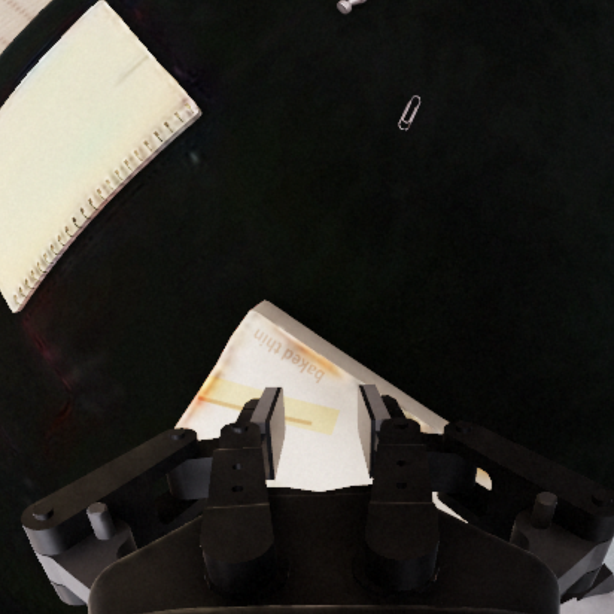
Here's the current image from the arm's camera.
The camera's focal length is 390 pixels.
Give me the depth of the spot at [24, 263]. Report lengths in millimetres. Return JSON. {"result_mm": 241}
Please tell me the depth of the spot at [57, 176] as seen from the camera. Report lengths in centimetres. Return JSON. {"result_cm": 23.2}
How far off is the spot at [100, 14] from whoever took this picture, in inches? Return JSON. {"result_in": 8.5}
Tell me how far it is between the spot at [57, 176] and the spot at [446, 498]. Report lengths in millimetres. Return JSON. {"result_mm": 301}
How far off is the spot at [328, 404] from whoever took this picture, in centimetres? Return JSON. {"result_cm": 20.3}
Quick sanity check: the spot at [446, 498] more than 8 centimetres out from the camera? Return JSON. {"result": true}
